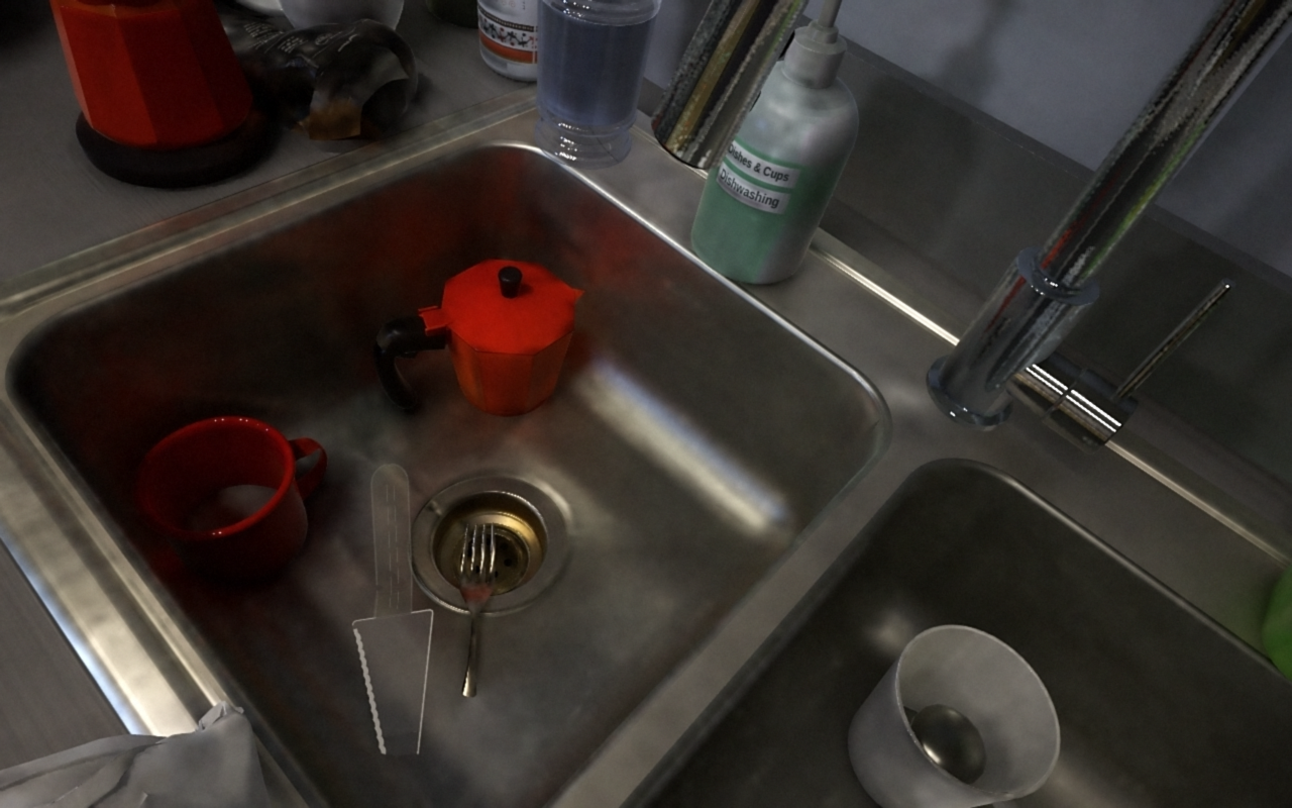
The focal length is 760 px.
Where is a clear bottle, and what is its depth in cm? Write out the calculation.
Position in the image: (587, 62)
Edge pixels: (537, 82), (641, 85)
Apparent span = √((641 − 537)² + (85 − 82)²) = 104 px
Real span ≈ 7.3 cm
Distance from the camera = focal length × real span ÷ apparent span = 760 × 7.3 ÷ 104 = 53.3 cm
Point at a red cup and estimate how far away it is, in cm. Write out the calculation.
Position in the image: (194, 460)
Edge pixels: (197, 573), (249, 418)
Apparent span = √((249 − 197)² + (573 − 418)²) = 163 px
Real span ≈ 10.4 cm
Distance from the camera = focal length × real span ÷ apparent span = 760 × 10.4 ÷ 163 = 48.5 cm
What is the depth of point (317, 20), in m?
0.563
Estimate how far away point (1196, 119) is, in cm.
30.8
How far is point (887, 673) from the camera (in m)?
0.461
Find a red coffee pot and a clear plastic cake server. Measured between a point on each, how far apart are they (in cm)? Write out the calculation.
Red coffee pot: pixel (494, 313), depth ≈ 56.8 cm
Clear plastic cake server: pixel (403, 630), depth ≈ 49.7 cm
Difference across the image ≈ 21.9 cm
Depth difference = 56.8 − 49.7 = 7.1 cm
Straight-line distance = √(difference across the image² + depth difference²) = √(21.9² + 7.1²) = 23.0 cm
